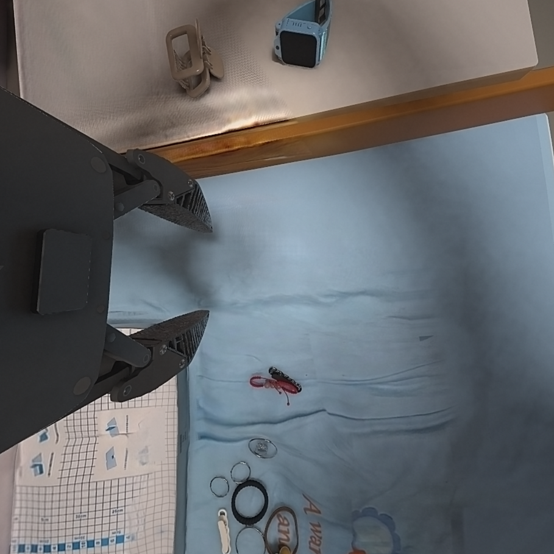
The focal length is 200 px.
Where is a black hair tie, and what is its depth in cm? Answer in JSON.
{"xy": [255, 518], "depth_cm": 29.7}
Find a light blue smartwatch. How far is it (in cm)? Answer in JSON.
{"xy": [304, 35], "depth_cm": 20.4}
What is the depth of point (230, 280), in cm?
27.9
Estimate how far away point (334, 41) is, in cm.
23.5
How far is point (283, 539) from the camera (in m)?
0.295
